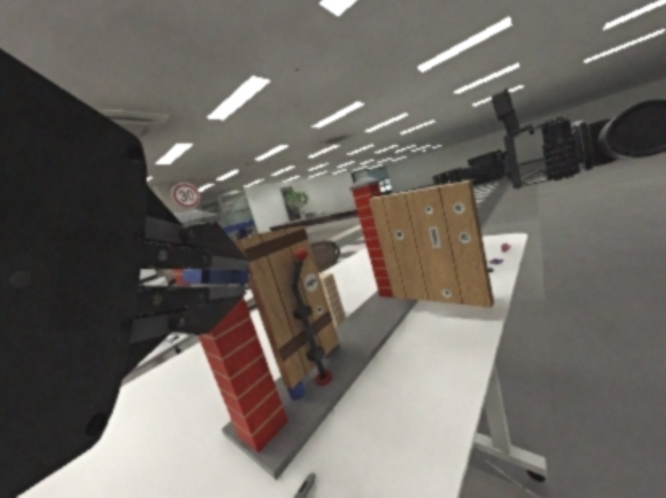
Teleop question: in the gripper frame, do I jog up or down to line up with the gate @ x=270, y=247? up
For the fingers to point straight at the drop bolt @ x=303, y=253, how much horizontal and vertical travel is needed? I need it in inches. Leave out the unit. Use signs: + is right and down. [0.3, -1.2]
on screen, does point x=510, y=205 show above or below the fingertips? above
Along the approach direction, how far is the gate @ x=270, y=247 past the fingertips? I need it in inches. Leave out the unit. 5.6
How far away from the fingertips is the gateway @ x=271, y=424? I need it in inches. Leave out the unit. 8.2
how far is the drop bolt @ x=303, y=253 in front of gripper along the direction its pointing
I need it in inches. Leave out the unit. 6.3
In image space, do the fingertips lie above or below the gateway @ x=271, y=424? above
